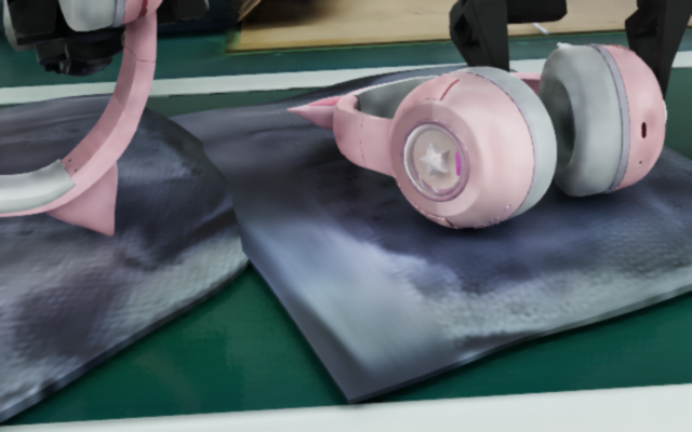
**Question:** How about the pink headphones at (x=532, y=137), does it exceed 200 millimetres across? Return JSON.
**Answer:** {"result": false}

**Question:** From end to end, how long is the pink headphones at (x=532, y=137) (millimeters)? Return JSON.
**Answer:** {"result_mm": 169}

